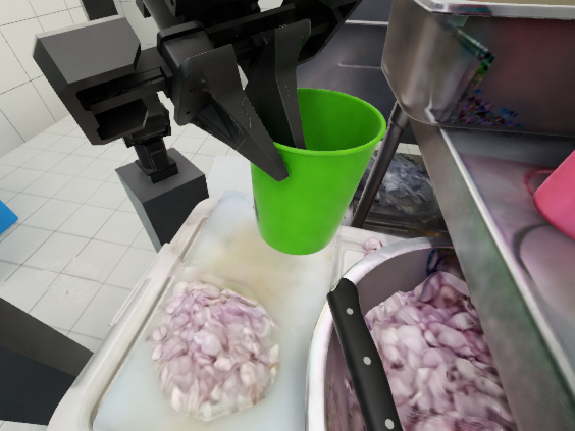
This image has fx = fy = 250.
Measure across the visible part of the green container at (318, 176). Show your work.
True span ≈ 14.1 cm
Edge pixels: (269, 245), (344, 93)
Apparent span = √((344 - 269)² + (245 - 93)²) = 169 px
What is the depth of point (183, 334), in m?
0.300
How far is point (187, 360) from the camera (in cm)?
27.2
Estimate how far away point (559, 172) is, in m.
0.176
